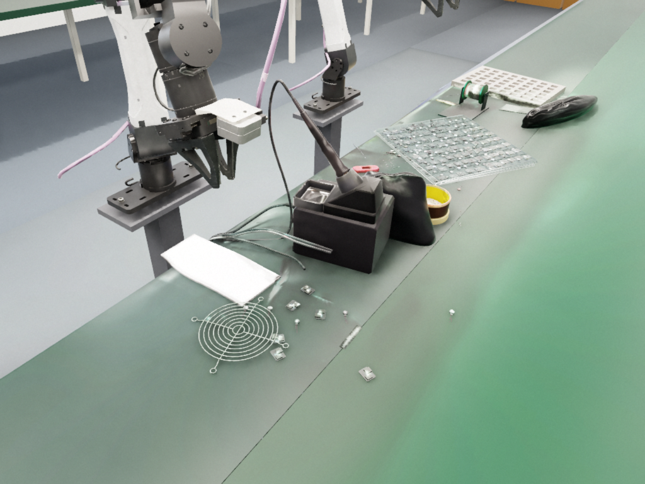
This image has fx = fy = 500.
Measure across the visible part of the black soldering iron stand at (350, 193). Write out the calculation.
Real size ≈ 14.4 cm
Opposite edges: (304, 182), (384, 201)
Size in the image = √((384 - 304)² + (201 - 182)²) = 82 px
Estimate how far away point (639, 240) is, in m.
0.958
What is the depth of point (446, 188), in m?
1.087
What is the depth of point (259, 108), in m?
0.621
